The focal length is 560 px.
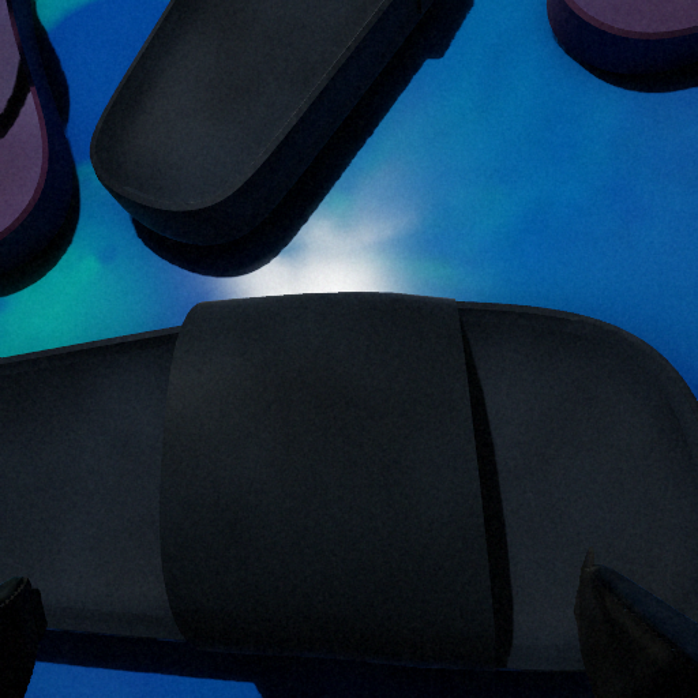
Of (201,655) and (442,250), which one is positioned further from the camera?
(442,250)

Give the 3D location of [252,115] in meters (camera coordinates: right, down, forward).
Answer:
(-0.035, -0.085, 0.206)

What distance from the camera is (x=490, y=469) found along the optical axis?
6.15 inches

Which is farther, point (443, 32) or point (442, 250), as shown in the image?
point (443, 32)

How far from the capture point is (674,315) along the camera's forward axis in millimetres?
180

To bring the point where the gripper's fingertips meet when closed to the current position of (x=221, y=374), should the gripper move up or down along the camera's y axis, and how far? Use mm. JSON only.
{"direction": "up", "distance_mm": 38}

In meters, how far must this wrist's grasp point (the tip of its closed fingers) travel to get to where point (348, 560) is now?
0.02

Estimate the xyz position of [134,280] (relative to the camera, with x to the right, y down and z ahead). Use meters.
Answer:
(-0.081, -0.026, 0.212)

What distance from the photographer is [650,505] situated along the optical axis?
14.1cm

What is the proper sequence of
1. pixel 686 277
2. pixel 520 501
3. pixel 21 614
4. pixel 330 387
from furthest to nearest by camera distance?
pixel 686 277
pixel 520 501
pixel 330 387
pixel 21 614

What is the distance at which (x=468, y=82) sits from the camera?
0.22m

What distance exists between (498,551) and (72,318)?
0.17 meters

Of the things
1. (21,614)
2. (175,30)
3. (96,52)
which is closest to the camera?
(21,614)

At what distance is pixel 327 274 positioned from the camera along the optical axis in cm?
20.2

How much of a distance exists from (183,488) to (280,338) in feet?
0.13

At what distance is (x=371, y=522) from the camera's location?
0.12 m

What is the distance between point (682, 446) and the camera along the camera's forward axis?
0.465 feet

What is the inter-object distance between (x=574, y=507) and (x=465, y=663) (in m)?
0.05

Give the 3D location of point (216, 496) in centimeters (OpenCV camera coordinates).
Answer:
(-2.8, 3.1, 11.9)

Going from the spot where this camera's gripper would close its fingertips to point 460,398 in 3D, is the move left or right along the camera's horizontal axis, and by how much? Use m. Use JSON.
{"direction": "right", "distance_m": 0.033}

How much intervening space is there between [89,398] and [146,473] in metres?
0.03

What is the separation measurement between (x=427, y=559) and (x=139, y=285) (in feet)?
0.49

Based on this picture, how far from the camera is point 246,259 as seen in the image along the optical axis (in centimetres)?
20.8

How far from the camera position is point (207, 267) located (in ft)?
0.69

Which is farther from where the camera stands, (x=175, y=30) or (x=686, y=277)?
(x=175, y=30)

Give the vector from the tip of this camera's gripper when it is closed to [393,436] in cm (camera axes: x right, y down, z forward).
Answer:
(1.7, -2.4, 2.8)
